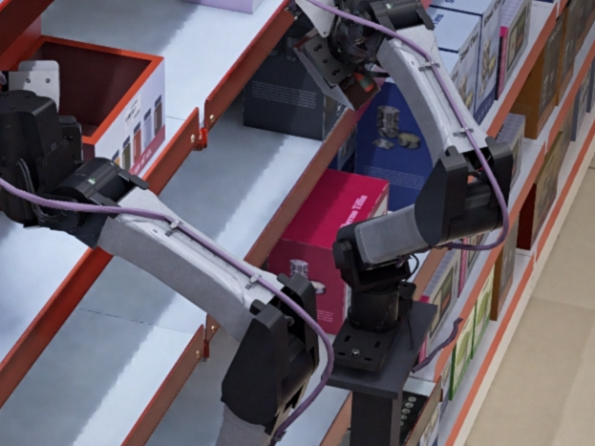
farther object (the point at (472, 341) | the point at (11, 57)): the point at (472, 341)
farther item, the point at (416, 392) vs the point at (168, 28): the point at (416, 392)
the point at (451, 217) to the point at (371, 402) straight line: 0.45 metres
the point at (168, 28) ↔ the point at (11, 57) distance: 0.39 metres
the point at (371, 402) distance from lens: 2.98 metres
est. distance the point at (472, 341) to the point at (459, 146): 1.92 metres
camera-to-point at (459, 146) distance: 2.60 metres
